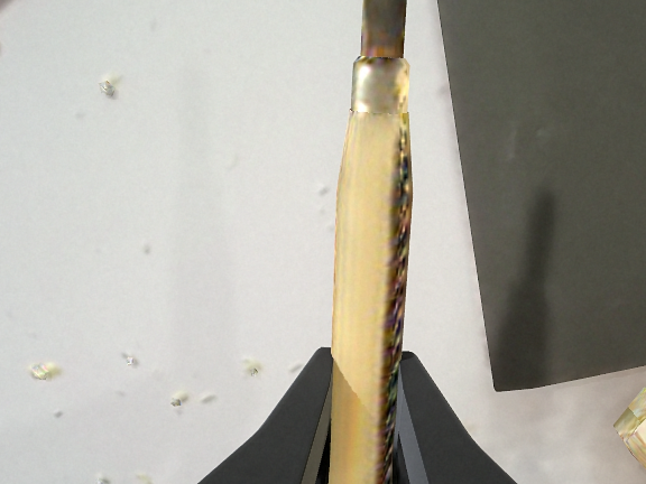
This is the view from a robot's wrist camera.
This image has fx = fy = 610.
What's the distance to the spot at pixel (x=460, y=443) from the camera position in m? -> 0.077 meters
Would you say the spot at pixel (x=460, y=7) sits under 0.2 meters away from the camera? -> Yes
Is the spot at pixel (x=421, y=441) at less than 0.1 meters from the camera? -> Yes
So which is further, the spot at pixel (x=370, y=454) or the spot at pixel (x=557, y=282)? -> The spot at pixel (x=557, y=282)
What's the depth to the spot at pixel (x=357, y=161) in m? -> 0.093 meters
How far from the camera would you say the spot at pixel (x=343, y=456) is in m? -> 0.108 meters
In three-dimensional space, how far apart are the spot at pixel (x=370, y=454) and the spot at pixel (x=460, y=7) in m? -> 0.099 meters
